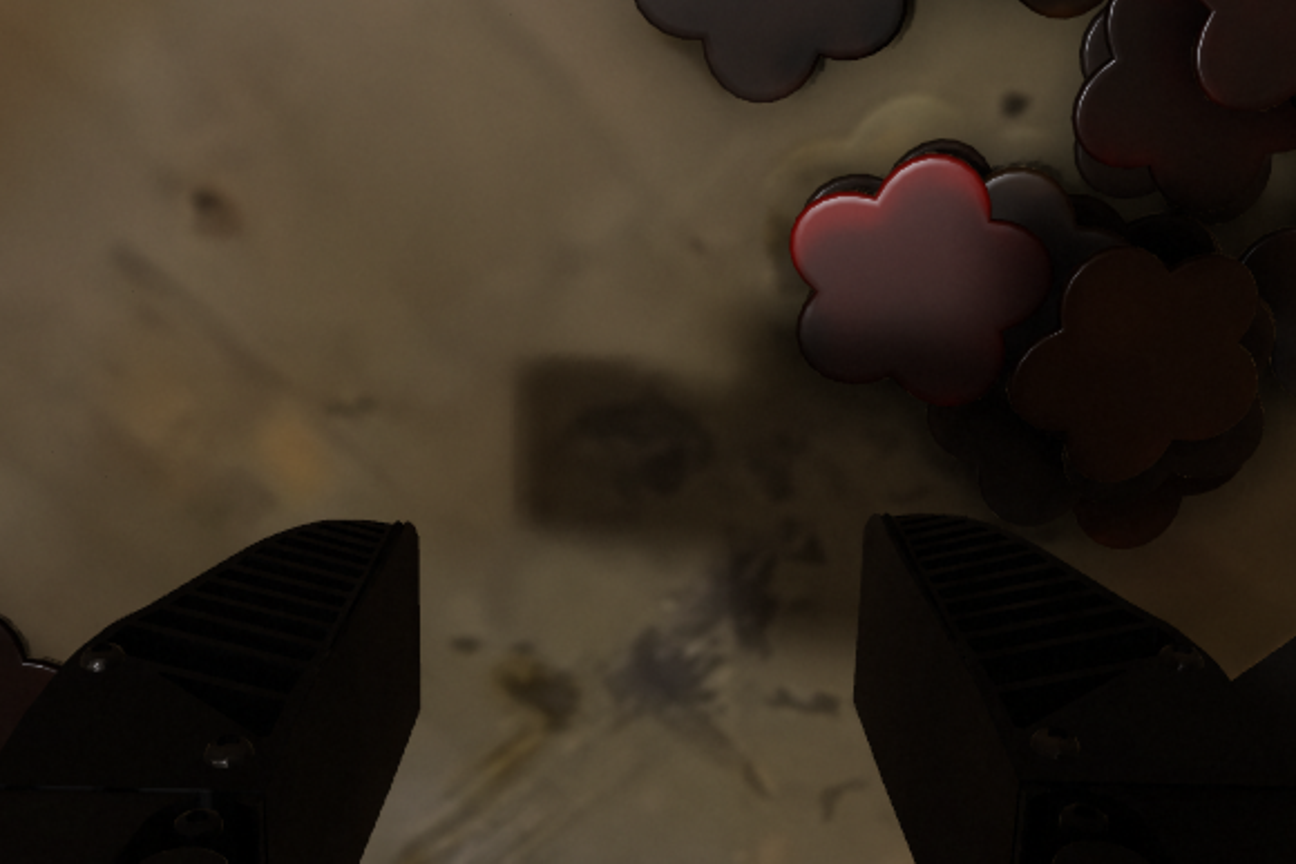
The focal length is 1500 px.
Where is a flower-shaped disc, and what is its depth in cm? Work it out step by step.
Position in the image: (915, 309)
Opposite edges: (788, 244), (1044, 303)
Size in the image = sqrt((1044 - 788)**2 + (303 - 244)**2) = 263 px
Real size ~ 4.1 cm
Distance = focal length * real size / size in the image = 1500 * 4.1 / 263 = 23.4 cm
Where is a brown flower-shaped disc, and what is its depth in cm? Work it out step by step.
Position in the image: (1194, 380)
Opposite edges: (1012, 363), (1255, 363)
Size in the image = 1255 - 1012 = 243 px
Real size ~ 4.0 cm
Distance = focal length * real size / size in the image = 1500 * 4.0 / 243 = 24.7 cm
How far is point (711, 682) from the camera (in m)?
0.273
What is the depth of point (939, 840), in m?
0.141
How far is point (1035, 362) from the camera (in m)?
0.232
